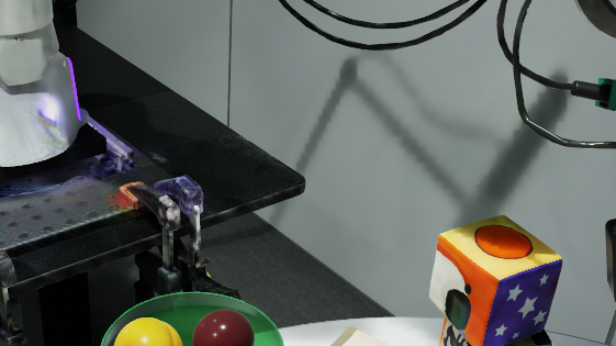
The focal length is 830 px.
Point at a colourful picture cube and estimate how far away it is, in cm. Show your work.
Pixel: (500, 300)
Endpoints: (434, 304), (560, 255)
Apparent span = sqrt((560 - 434)^2 + (304 - 255)^2) = 135 px
Physical span ≈ 11.8 cm
Distance from the camera = focal length * physical span / apparent span = 830 * 11.8 / 135 = 72.5 cm
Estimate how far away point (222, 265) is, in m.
2.174
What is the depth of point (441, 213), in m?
1.806
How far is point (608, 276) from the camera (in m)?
0.618
